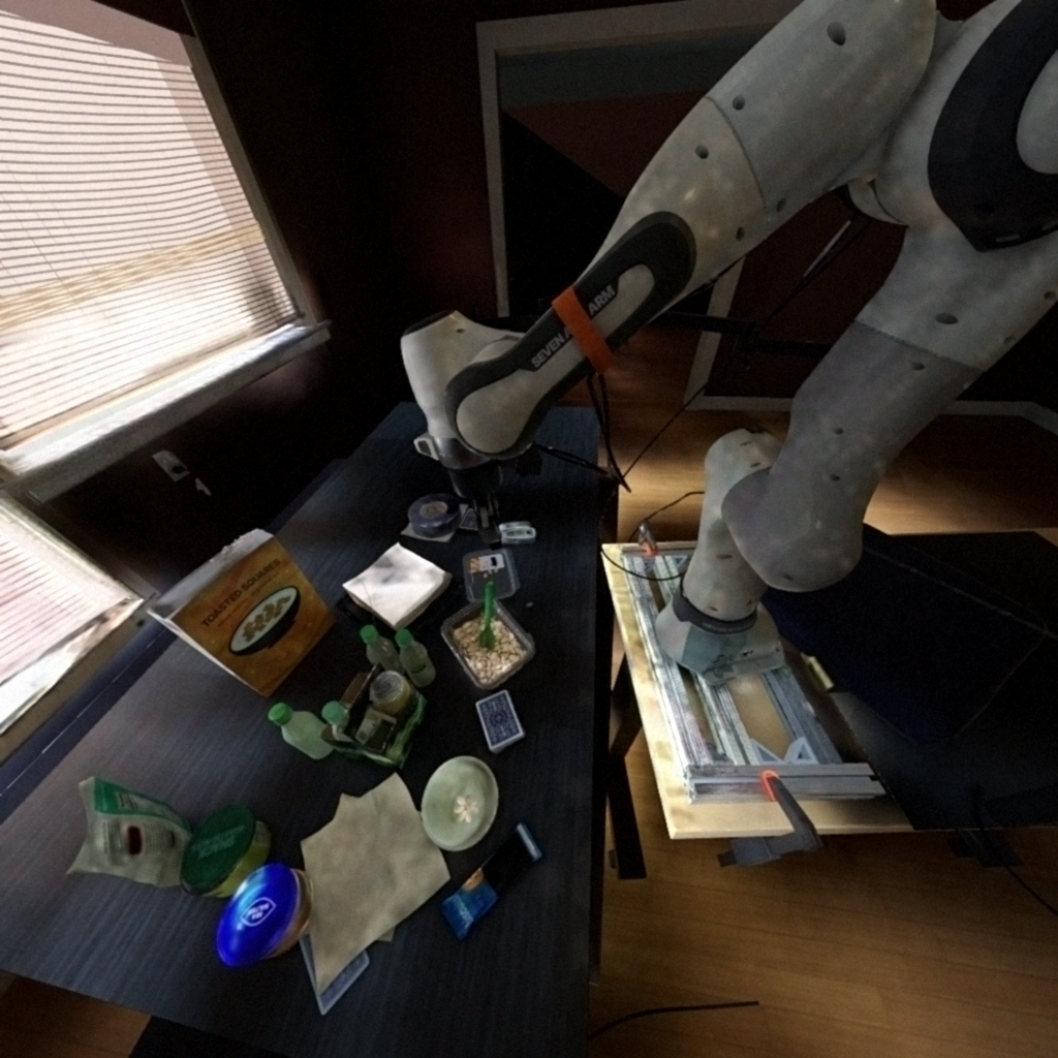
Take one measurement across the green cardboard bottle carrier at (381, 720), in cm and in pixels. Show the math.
Real size ≈ 15.0 cm
Endpoints: (342, 697), (415, 740)
Size in the image = √((415 − 342)² + (740 − 697)²) = 85 px
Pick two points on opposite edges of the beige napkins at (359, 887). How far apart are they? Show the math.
Real size ≈ 17.7 cm
Endpoints: (312, 834), (393, 925)
Size in the image = √((393 − 312)² + (925 − 834)²) = 122 px
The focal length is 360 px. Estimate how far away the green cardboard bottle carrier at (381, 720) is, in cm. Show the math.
Depth = focal length × real size / size in the image = 360 × 15.0 / 85 = 63.5 cm
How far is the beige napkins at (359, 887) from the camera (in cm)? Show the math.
Depth = focal length × real size / size in the image = 360 × 17.7 / 122 = 52.2 cm
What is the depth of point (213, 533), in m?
1.414
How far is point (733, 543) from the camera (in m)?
0.518
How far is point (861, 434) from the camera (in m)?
0.337
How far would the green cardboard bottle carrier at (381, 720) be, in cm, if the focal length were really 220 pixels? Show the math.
Depth = focal length × real size / size in the image = 220 × 15.0 / 85 = 38.8 cm
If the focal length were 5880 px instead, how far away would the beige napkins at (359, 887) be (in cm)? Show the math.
Depth = focal length × real size / size in the image = 5880 × 17.7 / 122 = 853.1 cm
